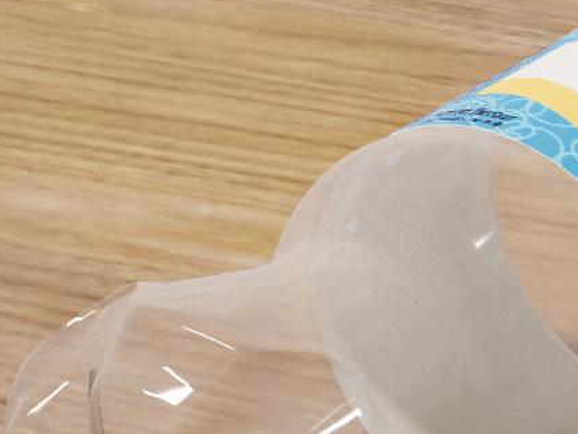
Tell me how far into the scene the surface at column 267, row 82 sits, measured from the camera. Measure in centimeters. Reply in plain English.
Somewhere near 68.8 centimeters.
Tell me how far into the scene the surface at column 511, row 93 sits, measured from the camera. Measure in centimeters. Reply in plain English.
Somewhere near 52.1 centimeters.
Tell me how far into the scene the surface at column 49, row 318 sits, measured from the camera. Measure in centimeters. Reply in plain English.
Somewhere near 60.0 centimeters.
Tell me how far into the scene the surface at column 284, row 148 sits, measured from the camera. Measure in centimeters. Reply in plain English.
Somewhere near 66.1 centimeters.
